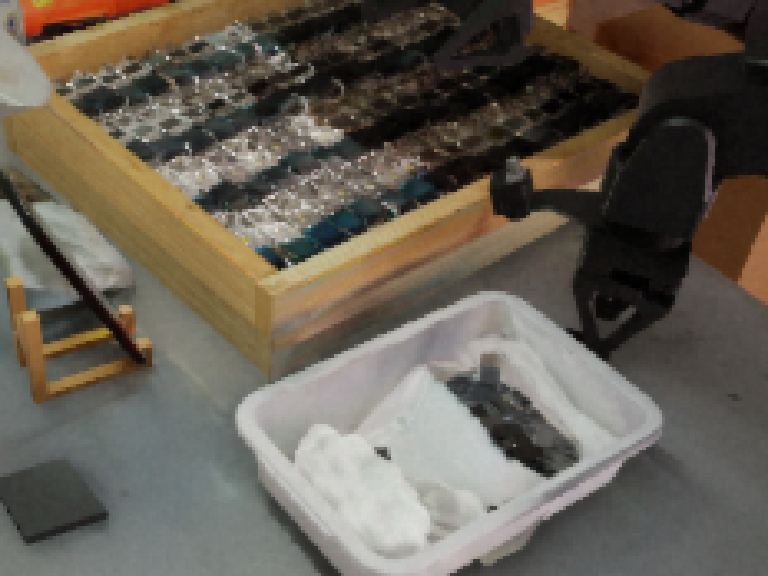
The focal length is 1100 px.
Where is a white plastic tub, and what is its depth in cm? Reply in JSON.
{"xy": [289, 402], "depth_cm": 70.9}
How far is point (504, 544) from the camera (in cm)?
68.8
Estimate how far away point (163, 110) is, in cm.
94.9
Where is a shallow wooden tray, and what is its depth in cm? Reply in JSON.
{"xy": [226, 263], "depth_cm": 77.2}
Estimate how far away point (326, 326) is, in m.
0.803
